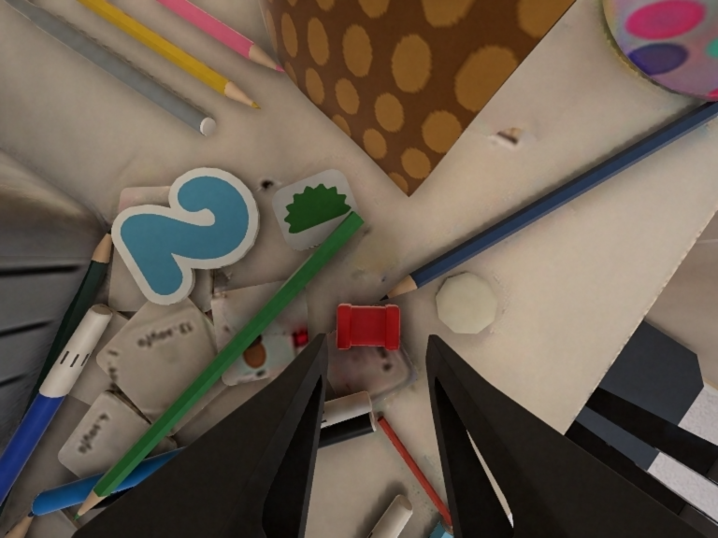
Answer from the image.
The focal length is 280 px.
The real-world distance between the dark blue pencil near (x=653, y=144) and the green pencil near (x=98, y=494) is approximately 27.0 cm.
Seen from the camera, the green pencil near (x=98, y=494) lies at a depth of 11.2 cm.
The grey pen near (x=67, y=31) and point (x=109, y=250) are 10.0 cm apart.
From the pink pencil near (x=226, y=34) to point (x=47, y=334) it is 15.5 cm.
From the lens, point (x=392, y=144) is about 10.7 cm away.
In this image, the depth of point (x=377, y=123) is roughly 10.5 cm.
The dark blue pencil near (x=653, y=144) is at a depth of 11.8 cm.
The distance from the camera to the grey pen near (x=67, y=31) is 12.6 cm.
